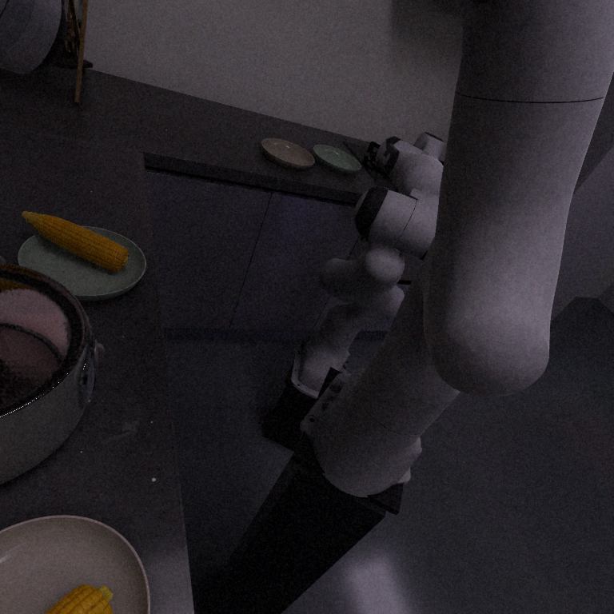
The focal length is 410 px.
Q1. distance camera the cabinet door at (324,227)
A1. around 1.54 m

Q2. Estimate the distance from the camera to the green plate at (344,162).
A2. around 1.65 m

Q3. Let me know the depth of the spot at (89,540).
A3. around 0.44 m

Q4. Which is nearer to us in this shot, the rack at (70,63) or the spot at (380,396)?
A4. the spot at (380,396)

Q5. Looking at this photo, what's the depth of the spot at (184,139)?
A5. around 1.30 m

